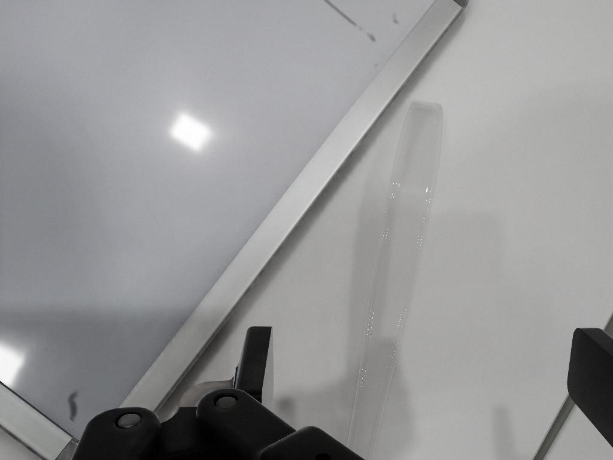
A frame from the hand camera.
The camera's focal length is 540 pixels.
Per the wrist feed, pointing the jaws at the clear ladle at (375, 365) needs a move down.
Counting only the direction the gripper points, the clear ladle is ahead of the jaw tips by 52 mm.
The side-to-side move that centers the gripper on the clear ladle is 5 mm to the left.
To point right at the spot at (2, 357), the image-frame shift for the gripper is down.
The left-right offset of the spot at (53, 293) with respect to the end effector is 135 mm to the left.
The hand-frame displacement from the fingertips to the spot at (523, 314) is 69 mm to the right, 27 mm down and 83 mm forward.
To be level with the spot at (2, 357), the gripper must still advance 36 mm.
